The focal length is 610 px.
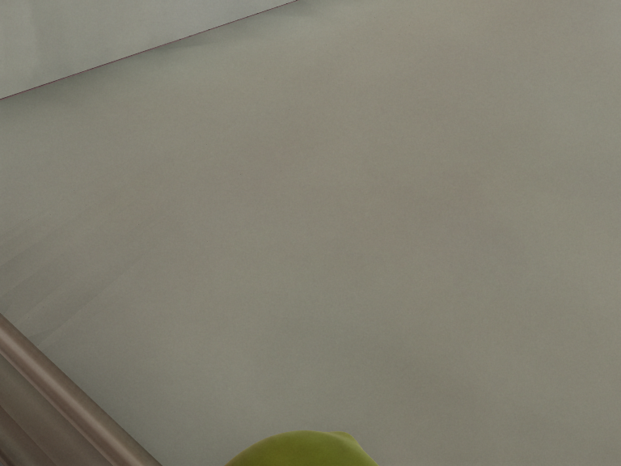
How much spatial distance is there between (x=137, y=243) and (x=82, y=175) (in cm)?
7.1

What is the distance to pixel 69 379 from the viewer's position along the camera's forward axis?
0.254m

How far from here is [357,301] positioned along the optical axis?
0.303m

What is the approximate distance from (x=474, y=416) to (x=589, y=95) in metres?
0.356

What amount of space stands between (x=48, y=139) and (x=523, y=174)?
1.013 ft

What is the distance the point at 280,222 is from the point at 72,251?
111 millimetres

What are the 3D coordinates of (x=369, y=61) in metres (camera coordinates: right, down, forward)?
(0.050, -0.147, 0.523)

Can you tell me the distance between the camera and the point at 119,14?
0.465 meters

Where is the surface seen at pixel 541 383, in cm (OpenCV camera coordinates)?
(10.3, 6.7, 27.4)

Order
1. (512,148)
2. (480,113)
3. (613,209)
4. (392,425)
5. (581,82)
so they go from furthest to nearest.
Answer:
(581,82)
(480,113)
(512,148)
(613,209)
(392,425)

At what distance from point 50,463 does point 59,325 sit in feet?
0.233

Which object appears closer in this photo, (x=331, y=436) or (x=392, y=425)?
(x=331, y=436)

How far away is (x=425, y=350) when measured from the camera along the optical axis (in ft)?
0.927

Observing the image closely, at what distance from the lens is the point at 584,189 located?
1.306 ft

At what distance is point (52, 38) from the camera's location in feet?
1.414

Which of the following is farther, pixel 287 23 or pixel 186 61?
pixel 287 23

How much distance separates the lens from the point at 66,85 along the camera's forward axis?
1.460 ft

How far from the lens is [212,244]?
1.069ft

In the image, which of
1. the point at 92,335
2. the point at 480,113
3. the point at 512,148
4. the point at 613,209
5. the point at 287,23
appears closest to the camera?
the point at 92,335

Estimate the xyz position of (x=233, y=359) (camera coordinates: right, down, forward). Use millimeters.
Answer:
(-34, 56, 269)

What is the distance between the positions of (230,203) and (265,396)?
0.133m

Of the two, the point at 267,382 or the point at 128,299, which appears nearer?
the point at 267,382

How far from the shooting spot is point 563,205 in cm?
38.3
